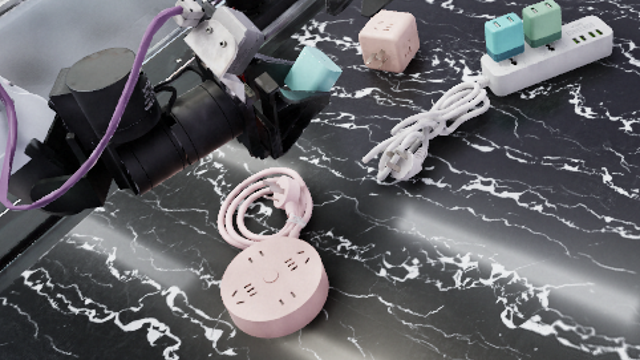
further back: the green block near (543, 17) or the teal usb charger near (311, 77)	The green block.
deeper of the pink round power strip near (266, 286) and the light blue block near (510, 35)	The light blue block.
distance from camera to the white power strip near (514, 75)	88.0 cm.
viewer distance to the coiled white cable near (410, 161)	81.0 cm.
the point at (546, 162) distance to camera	80.5 cm.
